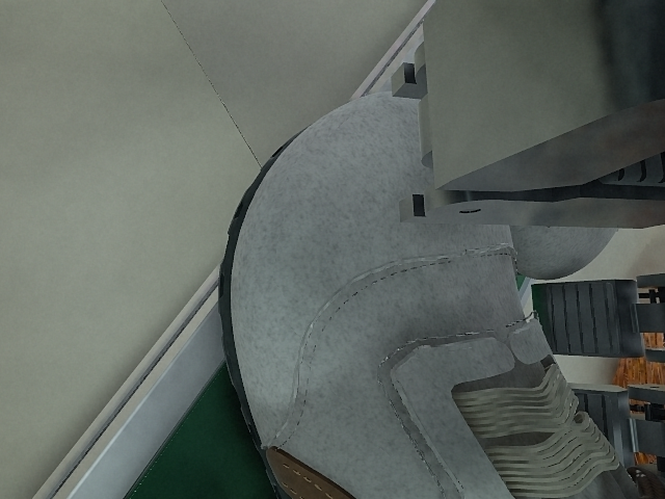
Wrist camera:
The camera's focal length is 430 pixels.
[INFO] range delta the spot at pixel [94, 45] minus the spot at pixel [530, 382]: 6 centimetres
[INFO] depth of the spot at pixel [129, 345]: 15 centimetres
[INFO] camera range to the spot at pixel [519, 486]: 8 centimetres
[INFO] farther of the spot at pixel [535, 397] and the spot at pixel [180, 263]: the spot at pixel [180, 263]
[INFO] the spot at pixel [145, 165] z-depth: 16 centimetres
